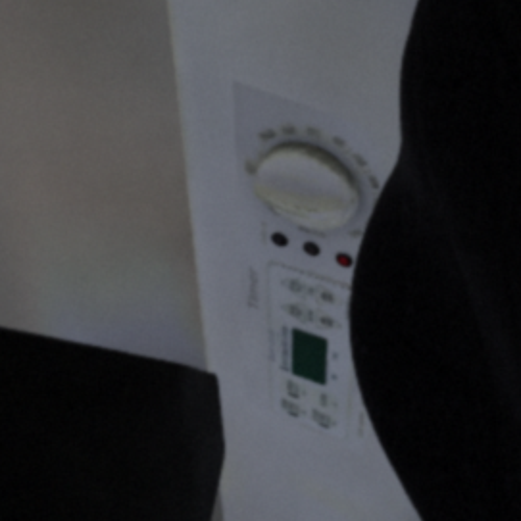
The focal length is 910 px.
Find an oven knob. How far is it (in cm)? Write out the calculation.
Position in the image: (308, 183)
Opposite edges: (259, 161), (355, 209)
Apparent size = √((355 - 259)² + (209 - 161)²) = 107 px
True size ≈ 5.0 cm
Depth = focal length · true size / apparent size = 910 · 5.0 / 107 = 42.5 cm
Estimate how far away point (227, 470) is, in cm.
64.0
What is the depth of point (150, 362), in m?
0.07
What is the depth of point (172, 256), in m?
0.83
